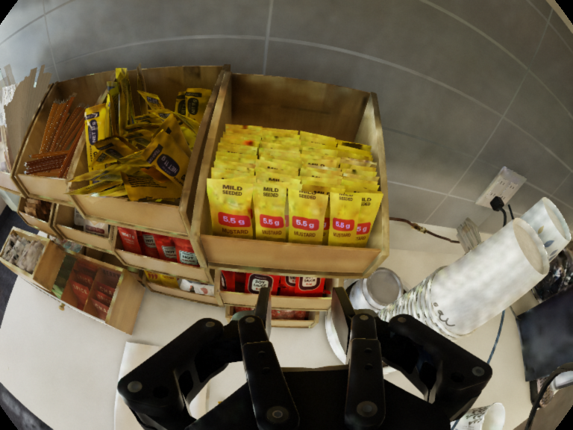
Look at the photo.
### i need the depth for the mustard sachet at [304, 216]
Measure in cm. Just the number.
19.2

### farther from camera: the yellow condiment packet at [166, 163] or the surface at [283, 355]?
surface at [283, 355]

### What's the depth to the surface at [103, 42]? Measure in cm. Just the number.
21.4

